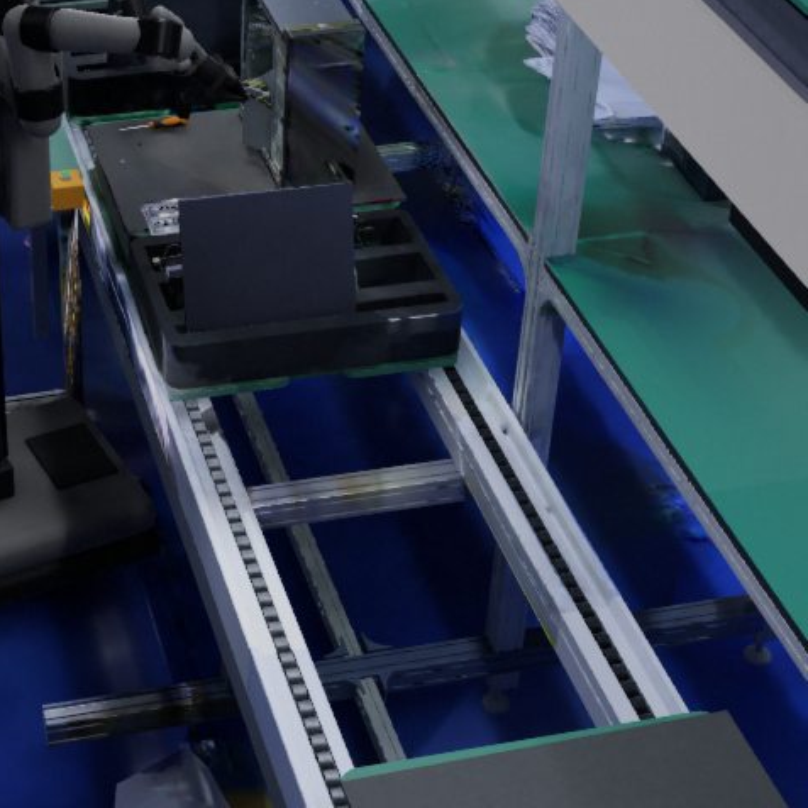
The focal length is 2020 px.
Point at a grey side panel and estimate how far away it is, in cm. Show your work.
Position in the image: (278, 254)
Opposite edges: (181, 266), (353, 247)
Size in pixels = √((353 − 181)² + (266 − 247)²) = 173 px
Real size ≈ 33.3 cm
Depth = focal length × real size ÷ size in pixels = 2020 × 33.3 ÷ 173 = 388.8 cm
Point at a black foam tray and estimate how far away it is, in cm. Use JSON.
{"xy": [426, 315], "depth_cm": 385.7}
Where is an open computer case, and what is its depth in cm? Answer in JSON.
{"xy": [315, 116], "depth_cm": 410.3}
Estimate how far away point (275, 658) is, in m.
3.27
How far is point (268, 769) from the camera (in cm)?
358.0
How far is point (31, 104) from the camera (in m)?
3.82
